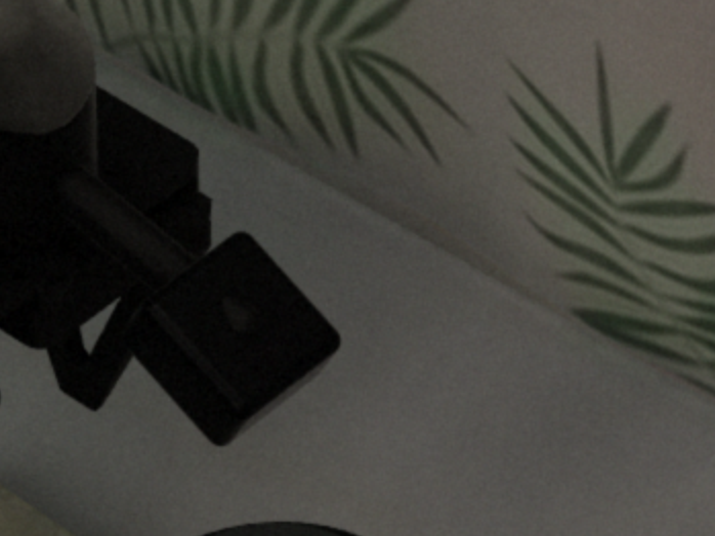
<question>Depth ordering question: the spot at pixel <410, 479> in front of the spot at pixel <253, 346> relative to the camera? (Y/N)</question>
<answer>N</answer>
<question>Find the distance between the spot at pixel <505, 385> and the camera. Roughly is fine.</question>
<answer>approx. 1.8 metres</answer>
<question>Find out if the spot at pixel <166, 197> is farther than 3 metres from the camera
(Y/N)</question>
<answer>N</answer>
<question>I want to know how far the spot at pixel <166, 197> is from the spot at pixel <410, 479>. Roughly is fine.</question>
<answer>approx. 0.2 metres</answer>
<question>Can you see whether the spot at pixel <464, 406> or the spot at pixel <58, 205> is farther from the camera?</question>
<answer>the spot at pixel <464, 406></answer>
